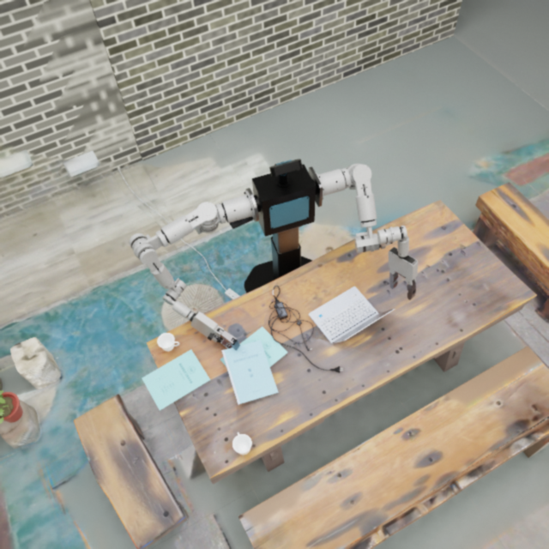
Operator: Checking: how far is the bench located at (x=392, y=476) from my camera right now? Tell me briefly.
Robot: Roughly 2.85m from the viewpoint.
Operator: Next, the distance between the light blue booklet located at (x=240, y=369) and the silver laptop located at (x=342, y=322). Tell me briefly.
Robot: Estimated: 0.61m.
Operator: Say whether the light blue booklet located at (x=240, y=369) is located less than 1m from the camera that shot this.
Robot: Nope.
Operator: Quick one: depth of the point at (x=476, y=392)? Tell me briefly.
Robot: Approximately 3.08m.
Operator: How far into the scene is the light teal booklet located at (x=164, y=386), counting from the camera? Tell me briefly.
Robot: Maybe 2.84m.
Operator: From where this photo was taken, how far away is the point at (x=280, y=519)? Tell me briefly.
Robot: It's 2.76m away.
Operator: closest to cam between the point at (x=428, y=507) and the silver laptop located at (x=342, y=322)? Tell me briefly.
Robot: The point at (x=428, y=507) sits closer.
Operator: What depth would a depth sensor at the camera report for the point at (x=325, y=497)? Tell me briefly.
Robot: Roughly 2.81m from the viewpoint.
